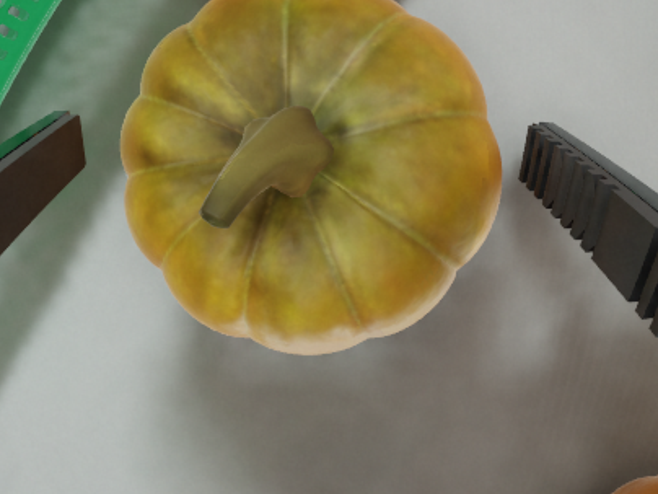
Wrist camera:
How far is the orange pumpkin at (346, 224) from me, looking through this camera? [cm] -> 8.1 centimeters
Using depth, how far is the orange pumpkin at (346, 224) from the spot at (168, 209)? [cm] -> 3.1 centimeters
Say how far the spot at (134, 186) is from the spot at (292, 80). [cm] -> 3.6 centimeters
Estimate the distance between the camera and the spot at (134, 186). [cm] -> 8.8 centimeters
